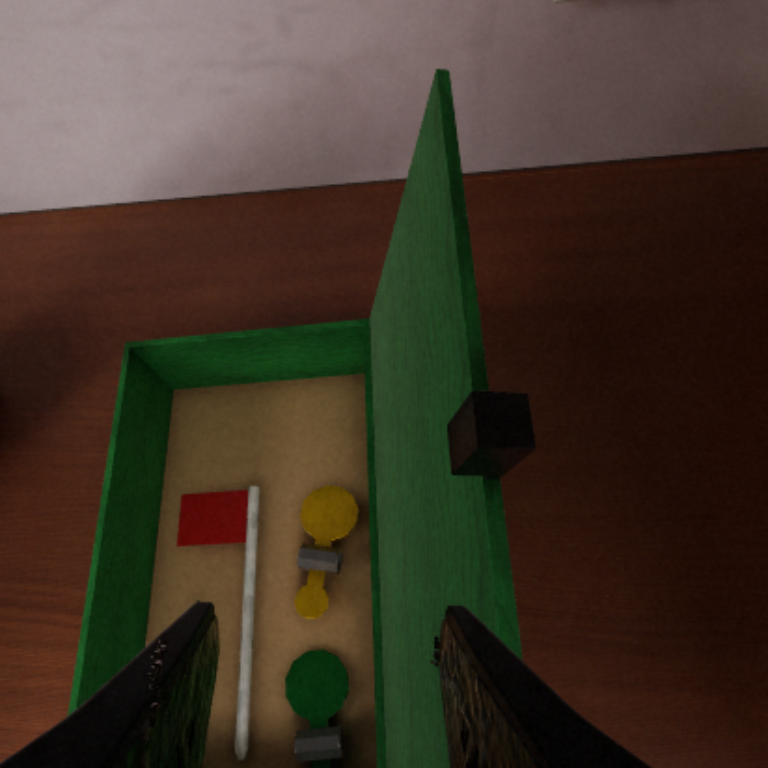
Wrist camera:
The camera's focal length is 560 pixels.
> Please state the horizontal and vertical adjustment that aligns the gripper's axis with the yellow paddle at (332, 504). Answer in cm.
0.4 centimeters left and 16.4 centimeters down
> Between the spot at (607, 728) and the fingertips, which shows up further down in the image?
the spot at (607, 728)
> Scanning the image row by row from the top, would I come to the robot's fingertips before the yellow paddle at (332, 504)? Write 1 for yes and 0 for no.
0
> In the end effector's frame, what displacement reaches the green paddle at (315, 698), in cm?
1.6 centimeters left, 25.7 centimeters down and 20.0 centimeters forward
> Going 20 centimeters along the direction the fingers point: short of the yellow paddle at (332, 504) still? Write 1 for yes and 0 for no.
1
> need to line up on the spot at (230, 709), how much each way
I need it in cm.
7.7 centimeters left and 27.5 centimeters down
